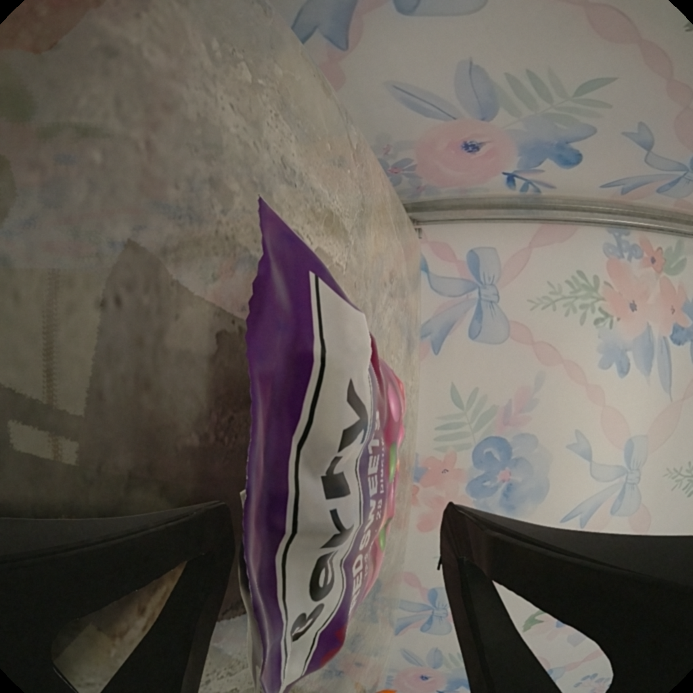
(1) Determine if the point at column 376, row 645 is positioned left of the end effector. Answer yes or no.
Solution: no
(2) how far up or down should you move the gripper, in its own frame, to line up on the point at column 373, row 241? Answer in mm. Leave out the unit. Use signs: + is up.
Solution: +109
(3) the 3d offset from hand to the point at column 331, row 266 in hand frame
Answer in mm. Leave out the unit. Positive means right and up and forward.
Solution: (-5, +78, +85)
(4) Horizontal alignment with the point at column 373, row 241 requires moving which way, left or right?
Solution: right
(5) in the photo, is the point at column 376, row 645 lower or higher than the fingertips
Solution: lower
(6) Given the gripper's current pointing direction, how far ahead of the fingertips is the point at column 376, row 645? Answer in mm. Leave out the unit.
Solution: 201
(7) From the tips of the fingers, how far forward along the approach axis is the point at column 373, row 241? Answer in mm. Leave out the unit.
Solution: 151
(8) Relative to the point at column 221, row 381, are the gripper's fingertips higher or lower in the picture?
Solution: lower
